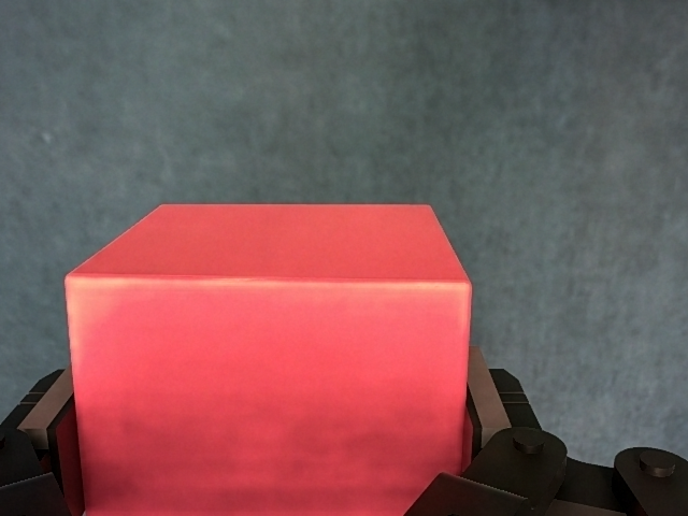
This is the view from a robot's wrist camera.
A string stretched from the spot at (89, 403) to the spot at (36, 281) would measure 19.1 cm.
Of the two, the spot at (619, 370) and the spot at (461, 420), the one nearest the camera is the spot at (461, 420).
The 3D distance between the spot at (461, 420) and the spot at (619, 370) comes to 21.3 cm.
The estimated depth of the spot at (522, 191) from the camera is 30.1 cm.
